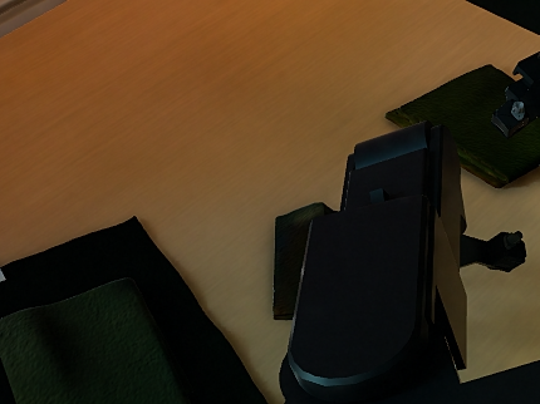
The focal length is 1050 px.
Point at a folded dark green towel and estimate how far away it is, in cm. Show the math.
Position in the image: (58, 365)
Opposite edges: (15, 398), (165, 340)
Span in pixels = sqrt((165 - 15)^2 + (398 - 340)^2) = 161 px
Real span: about 15.4 cm
Distance = focal length * real span / span in pixels = 1050 * 15.4 / 161 = 100.4 cm
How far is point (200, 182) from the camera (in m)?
1.166
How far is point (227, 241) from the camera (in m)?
1.107
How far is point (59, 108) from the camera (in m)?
1.249
